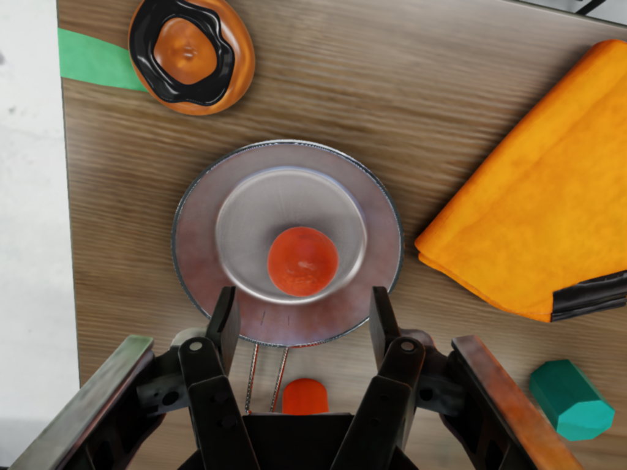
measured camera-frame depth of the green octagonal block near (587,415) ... 279 millimeters
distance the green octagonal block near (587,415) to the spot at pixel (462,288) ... 119 millimeters
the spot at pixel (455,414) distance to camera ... 139 millimeters
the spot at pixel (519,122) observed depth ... 230 millimeters
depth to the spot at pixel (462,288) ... 283 millimeters
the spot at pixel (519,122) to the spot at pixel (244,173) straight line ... 157 millimeters
